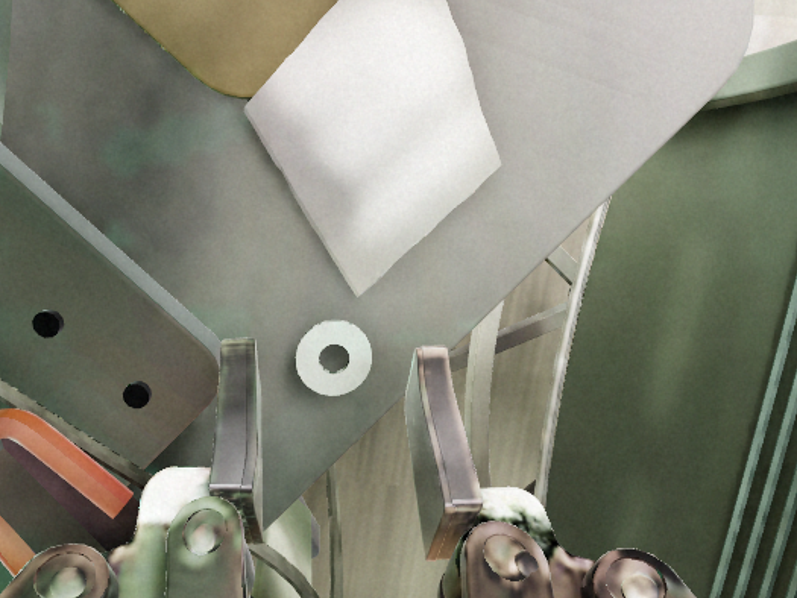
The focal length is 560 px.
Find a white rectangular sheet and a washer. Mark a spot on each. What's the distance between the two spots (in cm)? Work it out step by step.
White rectangular sheet: pixel (384, 70), depth ≈ 12.9 cm
Washer: pixel (305, 366), depth ≈ 14.3 cm
Gap in the image plane ≈ 7.2 cm
Depth gap = 14.3 - 12.9 = 1.4 cm
Total distance = √(gap in the image plane² + depth gap²) = √(7.2² + 1.4²) = 7.3 cm
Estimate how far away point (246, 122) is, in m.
0.13
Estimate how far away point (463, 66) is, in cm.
12.9
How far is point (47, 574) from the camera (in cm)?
8.1
